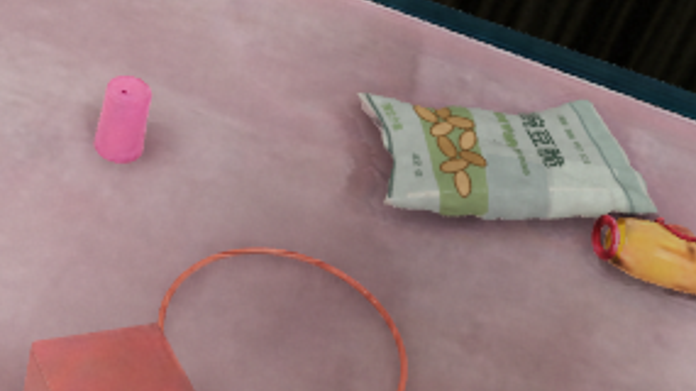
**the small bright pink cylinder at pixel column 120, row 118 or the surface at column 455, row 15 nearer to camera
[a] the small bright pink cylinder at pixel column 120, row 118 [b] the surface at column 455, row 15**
a

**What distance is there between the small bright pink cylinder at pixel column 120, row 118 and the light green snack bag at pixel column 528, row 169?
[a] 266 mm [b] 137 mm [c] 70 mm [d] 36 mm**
a

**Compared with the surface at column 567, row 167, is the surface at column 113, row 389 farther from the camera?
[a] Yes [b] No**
b

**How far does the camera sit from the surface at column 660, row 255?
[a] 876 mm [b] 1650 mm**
a

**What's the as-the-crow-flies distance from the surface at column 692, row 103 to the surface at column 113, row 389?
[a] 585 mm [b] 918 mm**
a

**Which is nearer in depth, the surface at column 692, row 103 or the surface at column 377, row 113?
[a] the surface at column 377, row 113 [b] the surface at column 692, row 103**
a

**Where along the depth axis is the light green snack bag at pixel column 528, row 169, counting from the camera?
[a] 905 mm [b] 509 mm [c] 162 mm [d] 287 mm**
a

